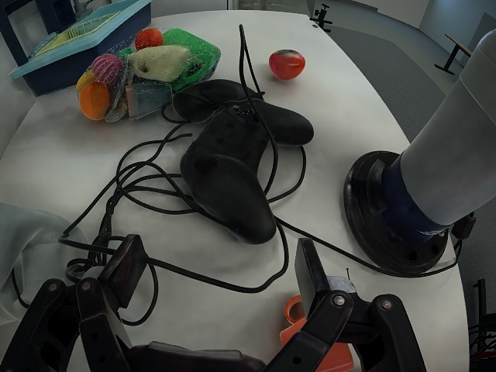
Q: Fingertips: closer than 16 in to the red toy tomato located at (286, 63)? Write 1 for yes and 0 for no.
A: 1
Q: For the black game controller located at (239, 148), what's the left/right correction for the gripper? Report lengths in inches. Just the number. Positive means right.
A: 0.4
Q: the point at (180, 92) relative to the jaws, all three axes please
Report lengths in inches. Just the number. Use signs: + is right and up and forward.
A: -2.4, 3.3, 6.3
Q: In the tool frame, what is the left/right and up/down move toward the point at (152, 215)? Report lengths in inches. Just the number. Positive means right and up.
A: -3.1, -1.3
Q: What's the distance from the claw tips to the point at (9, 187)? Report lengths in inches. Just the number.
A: 15.2
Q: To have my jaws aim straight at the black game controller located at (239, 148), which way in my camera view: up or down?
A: up
